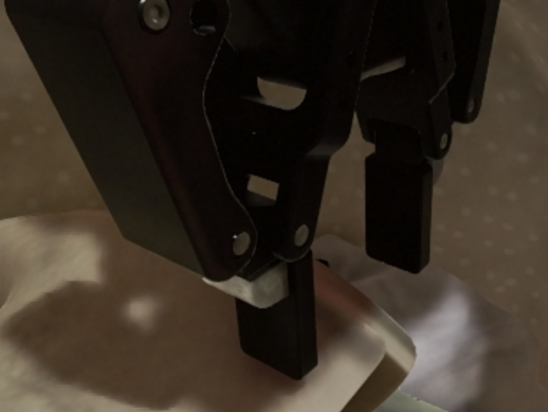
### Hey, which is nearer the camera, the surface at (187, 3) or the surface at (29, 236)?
The surface at (187, 3).

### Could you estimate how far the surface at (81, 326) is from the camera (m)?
0.190 m.

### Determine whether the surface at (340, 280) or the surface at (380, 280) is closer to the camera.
The surface at (340, 280).

